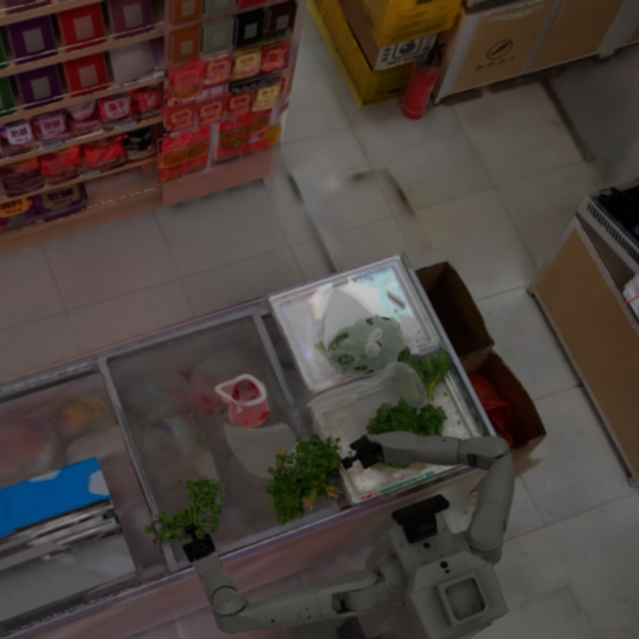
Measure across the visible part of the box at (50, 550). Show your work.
Actual size ≈ 46.6 cm
Endpoints: (26, 480), (68, 601)
Size in the image = √((68 - 26)² + (601 - 480)²) = 128 px
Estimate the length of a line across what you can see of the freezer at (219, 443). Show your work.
Actual size ≈ 92.4 cm
Endpoints: (177, 332), (256, 542)
Size in the image = √((256 - 177)² + (542 - 332)²) = 224 px
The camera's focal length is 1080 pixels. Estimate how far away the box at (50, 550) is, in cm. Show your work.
Distance = focal length · actual size / size in the image = 1080 · 46.6 / 128 = 393.2 cm
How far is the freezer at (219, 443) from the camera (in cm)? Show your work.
Distance = focal length · actual size / size in the image = 1080 · 92.4 / 224 = 445.5 cm
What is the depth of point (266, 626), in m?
3.392
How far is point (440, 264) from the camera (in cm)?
487.6
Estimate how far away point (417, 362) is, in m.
4.402
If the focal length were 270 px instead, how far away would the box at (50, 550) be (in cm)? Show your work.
Distance = focal length · actual size / size in the image = 270 · 46.6 / 128 = 98.3 cm
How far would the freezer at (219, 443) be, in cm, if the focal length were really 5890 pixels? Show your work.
Distance = focal length · actual size / size in the image = 5890 · 92.4 / 224 = 2429.6 cm
